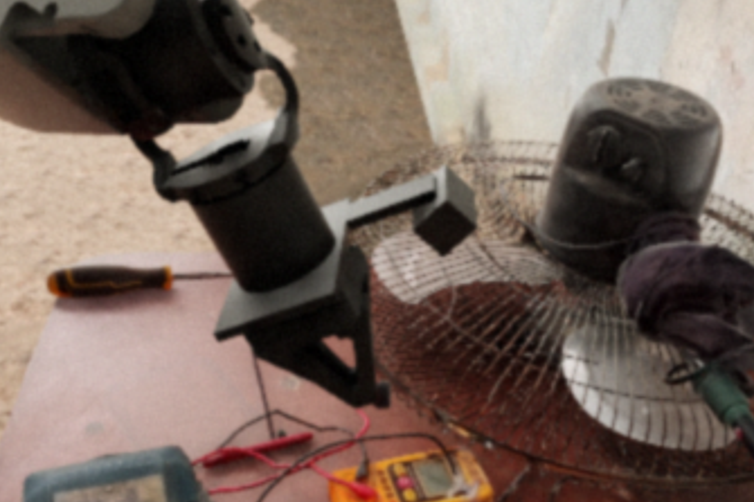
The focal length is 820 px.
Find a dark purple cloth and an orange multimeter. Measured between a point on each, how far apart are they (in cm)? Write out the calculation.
Dark purple cloth: at (701, 323), depth: about 53.9 cm
Orange multimeter: at (399, 498), depth: about 55.1 cm
Difference across the image: about 23.0 cm
Depth difference = 55.1 - 53.9 = 1.2 cm
Distance = sqrt(difference across the image^2 + depth difference^2) = sqrt(23.0^2 + 1.2^2) = 23.0 cm
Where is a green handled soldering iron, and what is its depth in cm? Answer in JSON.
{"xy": [730, 404], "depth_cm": 51.5}
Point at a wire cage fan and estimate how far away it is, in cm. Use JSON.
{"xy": [617, 140], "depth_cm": 60.0}
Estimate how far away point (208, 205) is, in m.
0.39
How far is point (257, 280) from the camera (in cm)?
41.5
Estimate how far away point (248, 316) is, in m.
0.41
